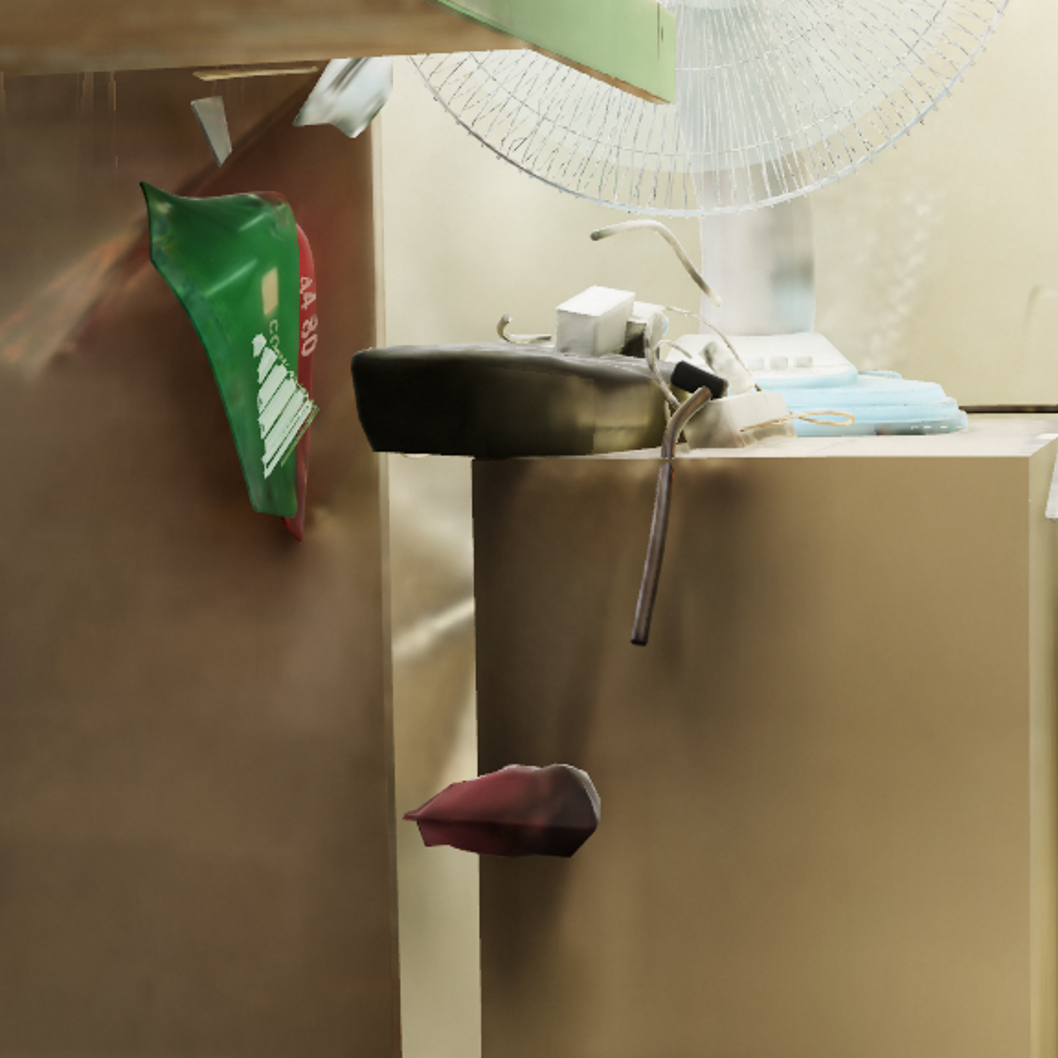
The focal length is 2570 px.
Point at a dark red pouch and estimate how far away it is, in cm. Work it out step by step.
Pixel: (561, 810)
Endpoints: (411, 810), (600, 810)
Size in pixels = 600 - 411 = 189 px
Actual size ≈ 10.8 cm
Depth = focal length × actual size / size in pixels = 2570 × 10.8 / 189 = 146.9 cm
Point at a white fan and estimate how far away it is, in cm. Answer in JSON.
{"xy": [796, 89], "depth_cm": 171.5}
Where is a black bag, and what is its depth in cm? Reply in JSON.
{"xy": [537, 416], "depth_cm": 147.1}
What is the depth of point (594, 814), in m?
1.38
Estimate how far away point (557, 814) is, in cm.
138.6
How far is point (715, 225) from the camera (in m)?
1.87
